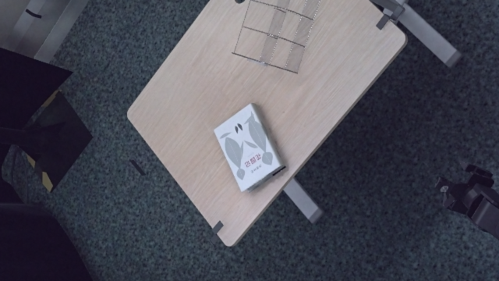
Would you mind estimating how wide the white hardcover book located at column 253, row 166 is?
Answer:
Around 0.5 ft across.
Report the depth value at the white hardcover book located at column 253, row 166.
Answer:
The white hardcover book located at column 253, row 166 sits about 8.4 ft away.
